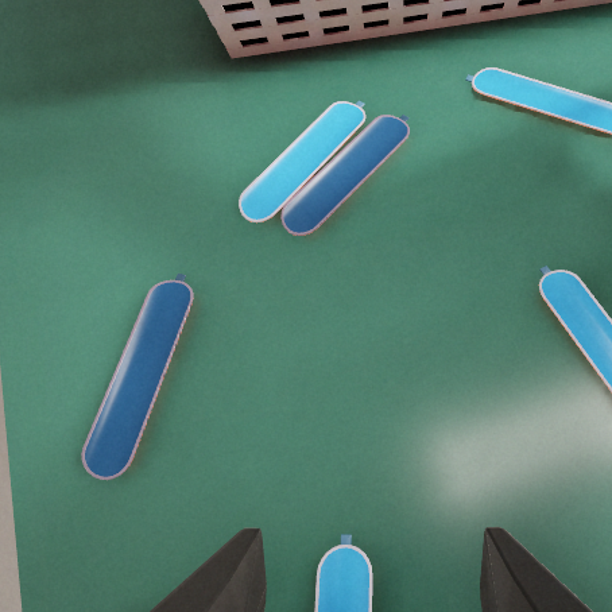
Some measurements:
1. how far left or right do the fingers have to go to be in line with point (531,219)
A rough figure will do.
2 in to the right
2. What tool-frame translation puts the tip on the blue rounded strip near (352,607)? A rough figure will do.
0 in to the left, 2 in down, 1 in forward
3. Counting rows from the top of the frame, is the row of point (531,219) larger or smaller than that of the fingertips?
smaller
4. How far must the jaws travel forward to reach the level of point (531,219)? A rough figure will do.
4 in
